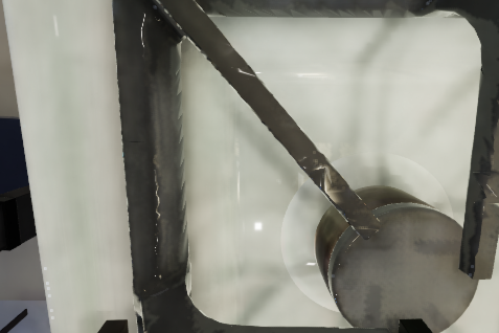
The spot at (92, 28) lies roughly 12.6 cm from the fingertips.
